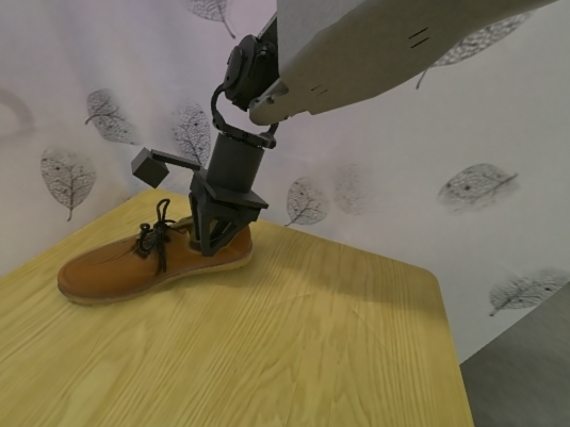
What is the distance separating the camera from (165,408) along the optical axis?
0.22 m

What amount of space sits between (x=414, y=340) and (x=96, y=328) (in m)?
0.40

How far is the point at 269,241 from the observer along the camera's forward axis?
1.425 ft

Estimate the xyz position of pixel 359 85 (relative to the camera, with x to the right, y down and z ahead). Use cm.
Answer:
(6.2, -11.0, 21.5)

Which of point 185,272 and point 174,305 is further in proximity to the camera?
point 185,272

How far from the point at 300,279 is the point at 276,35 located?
0.32 metres

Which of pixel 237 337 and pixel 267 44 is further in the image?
pixel 237 337

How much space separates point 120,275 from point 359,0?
1.160 ft

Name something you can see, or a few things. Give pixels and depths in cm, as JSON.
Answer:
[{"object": "brown shoe", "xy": [109, 282], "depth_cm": 27.8}]

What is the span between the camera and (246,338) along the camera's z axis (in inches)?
11.35

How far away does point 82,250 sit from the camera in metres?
0.35

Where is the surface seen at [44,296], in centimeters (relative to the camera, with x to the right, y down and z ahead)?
(-32.3, 11.1, 28.7)

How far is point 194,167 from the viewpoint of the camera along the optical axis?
0.25 meters

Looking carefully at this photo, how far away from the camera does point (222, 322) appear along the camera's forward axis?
0.30 m

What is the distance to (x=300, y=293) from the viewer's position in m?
0.35

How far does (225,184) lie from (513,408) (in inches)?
54.21

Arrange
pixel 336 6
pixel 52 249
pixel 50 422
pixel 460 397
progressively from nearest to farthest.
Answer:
pixel 336 6 < pixel 50 422 < pixel 460 397 < pixel 52 249

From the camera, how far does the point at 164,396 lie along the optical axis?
0.23 m
